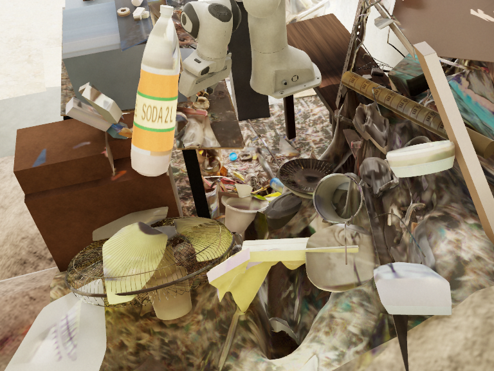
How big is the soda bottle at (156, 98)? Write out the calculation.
True span ≈ 41.5 cm
Edges: (149, 176), (164, 23)
Apparent span = √((164 − 149)² + (176 − 23)²) = 154 px
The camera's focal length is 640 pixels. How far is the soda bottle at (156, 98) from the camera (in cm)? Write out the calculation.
Distance from the camera = focal length × true span / apparent span = 640 × 41.5 / 154 = 172.5 cm
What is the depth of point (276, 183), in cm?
223.5
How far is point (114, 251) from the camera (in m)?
1.627
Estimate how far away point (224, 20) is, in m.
1.754
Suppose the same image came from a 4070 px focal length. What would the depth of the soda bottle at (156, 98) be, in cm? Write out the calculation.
Distance from the camera = focal length × true span / apparent span = 4070 × 41.5 / 154 = 1096.8 cm
